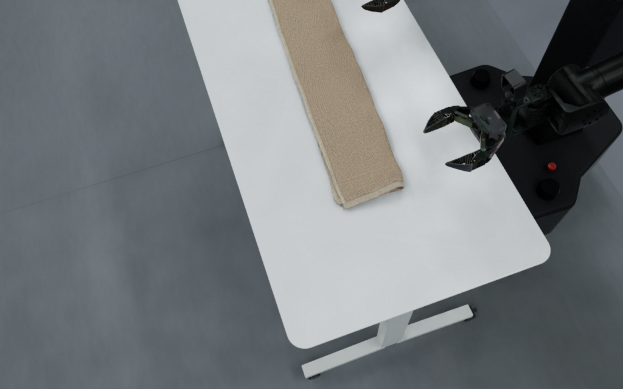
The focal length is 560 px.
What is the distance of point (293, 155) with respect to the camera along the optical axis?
1.36 metres

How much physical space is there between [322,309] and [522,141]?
3.494ft

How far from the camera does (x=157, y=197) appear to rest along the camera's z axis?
2237 millimetres

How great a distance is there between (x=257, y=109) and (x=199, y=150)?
95.8 cm

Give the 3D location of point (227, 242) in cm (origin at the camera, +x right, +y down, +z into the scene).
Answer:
(-32.1, 18.5, 212.9)

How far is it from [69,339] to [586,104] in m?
1.82

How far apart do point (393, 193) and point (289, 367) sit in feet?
2.94

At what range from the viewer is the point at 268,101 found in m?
1.44

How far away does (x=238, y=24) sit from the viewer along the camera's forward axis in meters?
1.57

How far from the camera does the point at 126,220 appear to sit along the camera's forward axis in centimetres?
220.1

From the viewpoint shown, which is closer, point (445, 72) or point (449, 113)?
point (449, 113)

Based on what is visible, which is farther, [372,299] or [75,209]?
[75,209]

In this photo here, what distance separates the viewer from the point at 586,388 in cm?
181.5

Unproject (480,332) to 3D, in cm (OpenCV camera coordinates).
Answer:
(58.5, 47.6, 191.7)

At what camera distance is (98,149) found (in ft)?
7.75

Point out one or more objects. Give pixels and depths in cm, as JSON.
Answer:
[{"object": "long brown towel strip", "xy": [330, 73], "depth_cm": 145.1}]

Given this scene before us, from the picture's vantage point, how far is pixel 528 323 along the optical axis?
1921 millimetres
